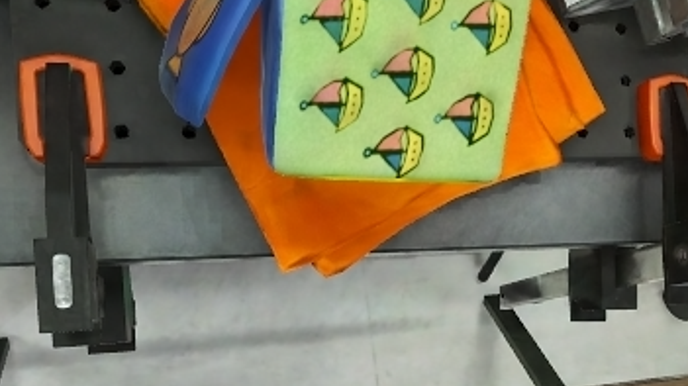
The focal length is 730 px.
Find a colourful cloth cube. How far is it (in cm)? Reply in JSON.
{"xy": [344, 67], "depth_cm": 21.9}
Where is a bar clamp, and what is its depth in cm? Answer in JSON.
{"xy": [661, 118], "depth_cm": 34.7}
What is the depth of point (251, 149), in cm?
29.7
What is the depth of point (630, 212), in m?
0.363
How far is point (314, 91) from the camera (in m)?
0.221
